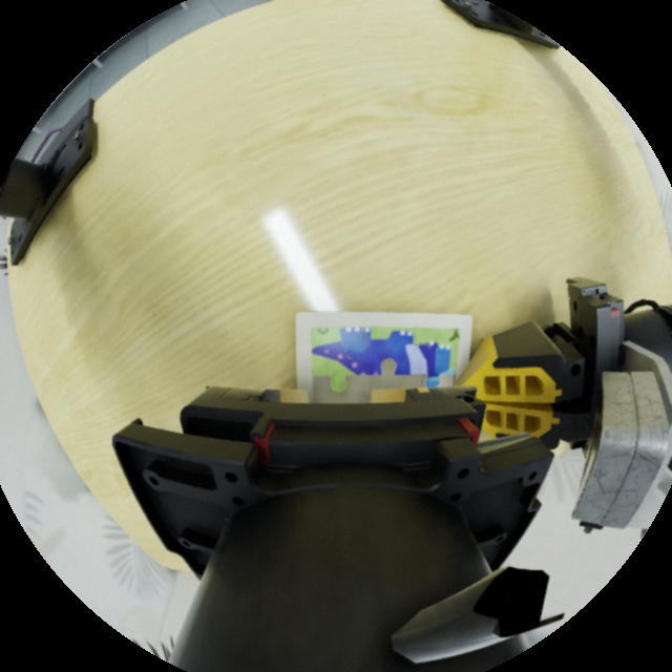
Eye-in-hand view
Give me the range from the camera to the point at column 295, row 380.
5.9 inches
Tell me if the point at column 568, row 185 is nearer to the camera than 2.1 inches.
no
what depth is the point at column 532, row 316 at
5.7 inches
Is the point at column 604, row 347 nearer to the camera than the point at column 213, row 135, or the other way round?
the point at column 604, row 347
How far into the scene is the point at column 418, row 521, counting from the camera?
1.1 inches
